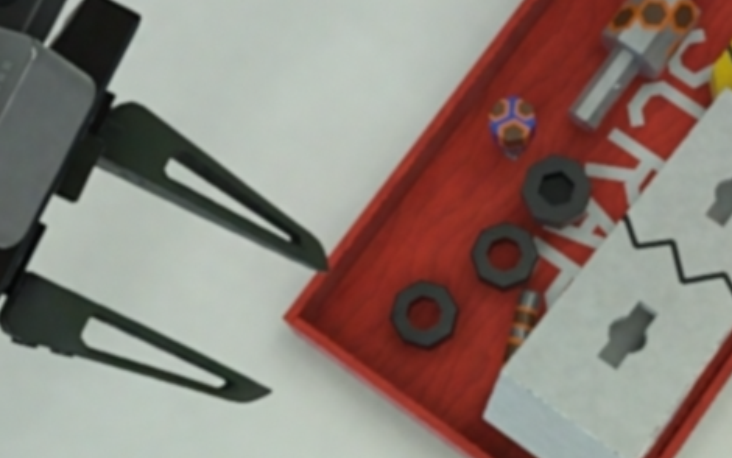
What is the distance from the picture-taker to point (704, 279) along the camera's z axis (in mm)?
633

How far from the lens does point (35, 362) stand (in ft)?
2.361

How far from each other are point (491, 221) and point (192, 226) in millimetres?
116

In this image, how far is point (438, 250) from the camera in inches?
27.87

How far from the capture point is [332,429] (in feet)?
2.303

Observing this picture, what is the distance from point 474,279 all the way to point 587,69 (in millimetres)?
94

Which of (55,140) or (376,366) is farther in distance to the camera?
(376,366)

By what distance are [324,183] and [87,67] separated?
246mm

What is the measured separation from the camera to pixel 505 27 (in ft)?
2.287

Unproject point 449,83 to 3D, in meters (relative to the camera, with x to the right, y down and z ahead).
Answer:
(0.033, -0.057, 0.728)

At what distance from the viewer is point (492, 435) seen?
0.690 m

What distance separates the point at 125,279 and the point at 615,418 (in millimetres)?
214

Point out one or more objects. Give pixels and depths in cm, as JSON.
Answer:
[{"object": "faceted metal component", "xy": [648, 52], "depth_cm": 69.2}, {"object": "patterned stop", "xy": [511, 116], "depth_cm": 67.3}, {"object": "light grey rectangular block", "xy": [675, 313], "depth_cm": 62.5}]

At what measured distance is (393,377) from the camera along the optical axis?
698 mm

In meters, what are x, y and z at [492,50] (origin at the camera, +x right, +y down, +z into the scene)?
(0.048, -0.067, 0.695)

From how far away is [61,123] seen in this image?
41.5 centimetres
